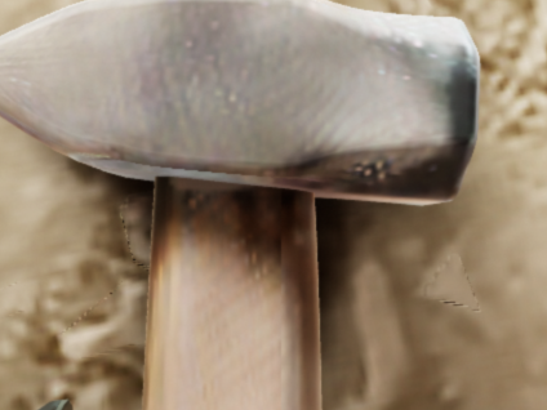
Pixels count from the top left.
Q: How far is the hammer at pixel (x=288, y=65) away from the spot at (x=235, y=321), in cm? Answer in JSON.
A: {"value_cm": 3.8}
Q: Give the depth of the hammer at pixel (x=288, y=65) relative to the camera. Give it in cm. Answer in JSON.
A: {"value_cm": 8.0}
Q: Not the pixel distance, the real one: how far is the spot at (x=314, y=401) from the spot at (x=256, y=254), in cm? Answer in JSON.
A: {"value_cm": 2.3}
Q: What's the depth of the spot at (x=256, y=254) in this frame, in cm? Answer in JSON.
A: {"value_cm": 8.6}
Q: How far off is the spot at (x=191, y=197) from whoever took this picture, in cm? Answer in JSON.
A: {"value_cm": 8.7}
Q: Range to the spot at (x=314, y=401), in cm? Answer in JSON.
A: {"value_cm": 8.9}
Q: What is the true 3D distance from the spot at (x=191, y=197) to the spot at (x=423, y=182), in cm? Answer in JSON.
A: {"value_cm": 3.4}
